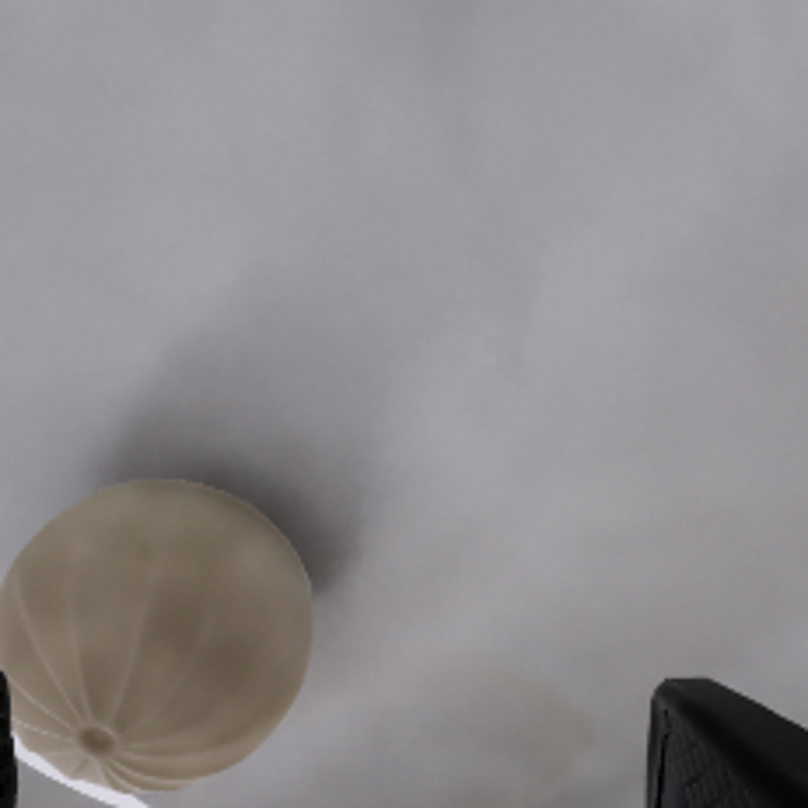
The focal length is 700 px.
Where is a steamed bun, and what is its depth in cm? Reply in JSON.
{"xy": [148, 578], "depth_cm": 10.0}
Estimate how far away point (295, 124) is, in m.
0.105
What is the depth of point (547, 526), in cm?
13.3
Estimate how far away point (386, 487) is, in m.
0.129
